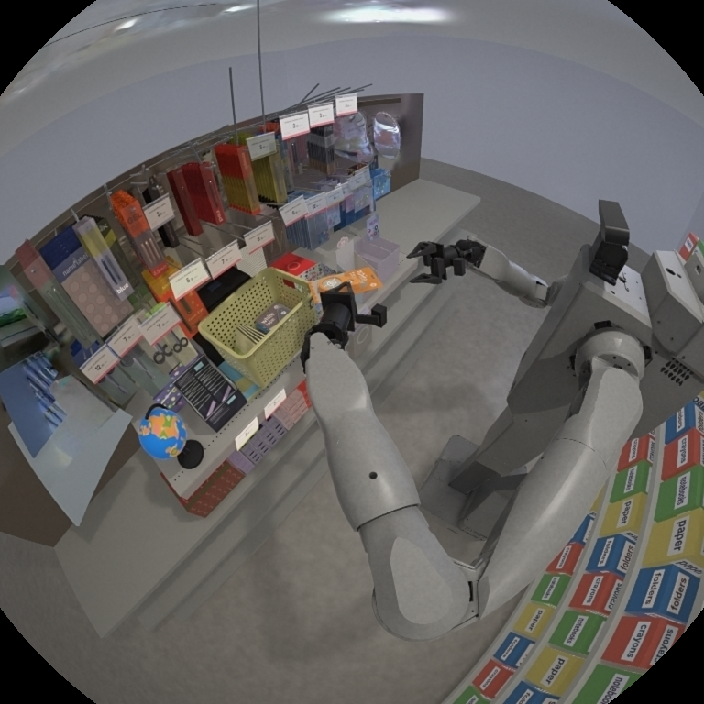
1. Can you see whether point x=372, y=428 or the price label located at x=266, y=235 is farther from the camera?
The price label located at x=266, y=235.
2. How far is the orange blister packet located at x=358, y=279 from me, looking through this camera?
69.9 cm.
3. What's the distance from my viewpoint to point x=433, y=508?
143.4 cm.
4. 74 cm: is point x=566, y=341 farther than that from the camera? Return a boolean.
False
